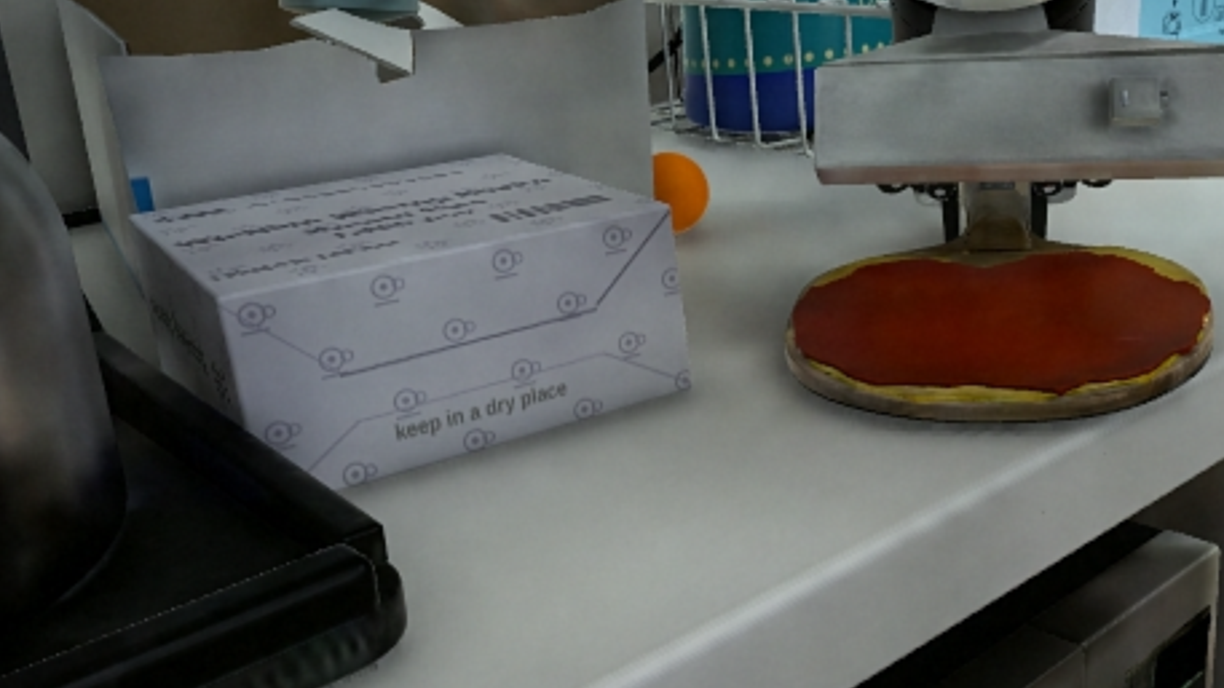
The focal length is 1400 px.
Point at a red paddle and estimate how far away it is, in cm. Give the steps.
Pixel: (952, 357)
Endpoints: (796, 302), (1209, 302)
Size in pixels = 1209 - 796 = 413 px
Actual size ≈ 14.8 cm
Depth = focal length × actual size / size in pixels = 1400 × 14.8 / 413 = 50.2 cm
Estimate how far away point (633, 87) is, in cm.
60.0
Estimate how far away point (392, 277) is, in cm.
41.4
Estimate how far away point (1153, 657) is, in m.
0.546
